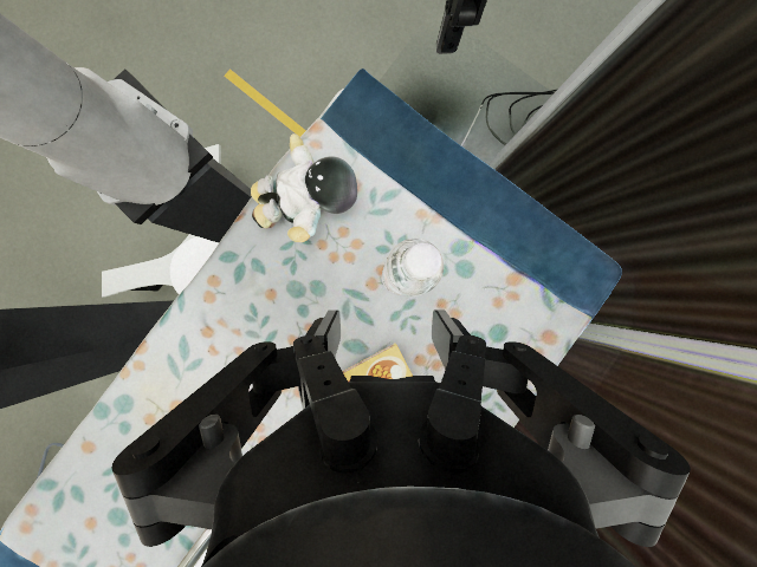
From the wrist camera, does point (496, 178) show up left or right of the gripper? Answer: right
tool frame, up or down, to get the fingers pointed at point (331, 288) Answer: down
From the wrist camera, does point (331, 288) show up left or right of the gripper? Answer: left
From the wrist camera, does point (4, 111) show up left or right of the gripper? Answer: left
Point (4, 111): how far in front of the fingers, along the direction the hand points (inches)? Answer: 4.8 in
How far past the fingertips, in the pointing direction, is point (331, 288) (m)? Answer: 0.250 m
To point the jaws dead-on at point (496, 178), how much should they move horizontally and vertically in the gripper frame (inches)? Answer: right by 8.0 in; up by 5.2 in
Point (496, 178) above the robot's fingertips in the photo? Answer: yes
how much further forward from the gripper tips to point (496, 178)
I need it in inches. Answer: 12.4 in
